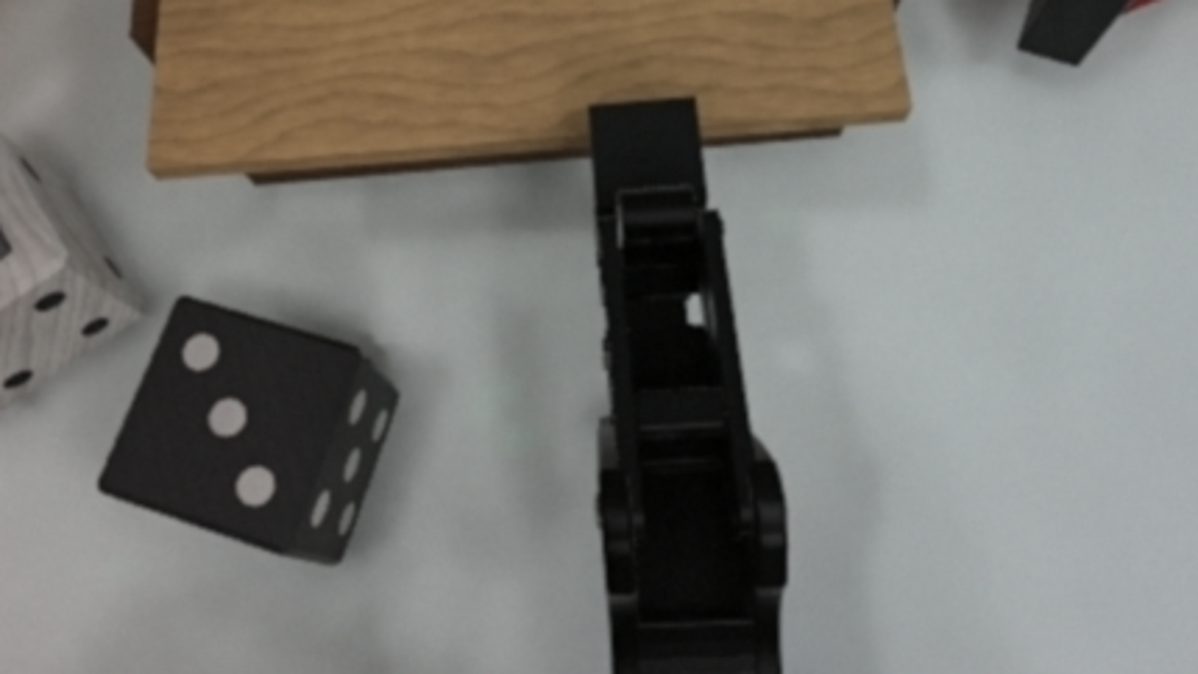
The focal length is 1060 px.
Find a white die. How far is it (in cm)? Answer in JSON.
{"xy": [45, 316], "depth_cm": 26.7}
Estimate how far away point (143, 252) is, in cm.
30.6
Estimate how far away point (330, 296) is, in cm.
29.5
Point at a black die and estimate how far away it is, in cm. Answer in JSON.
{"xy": [291, 480], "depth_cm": 22.9}
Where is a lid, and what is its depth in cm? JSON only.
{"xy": [500, 12], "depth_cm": 21.6}
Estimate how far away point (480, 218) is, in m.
0.299
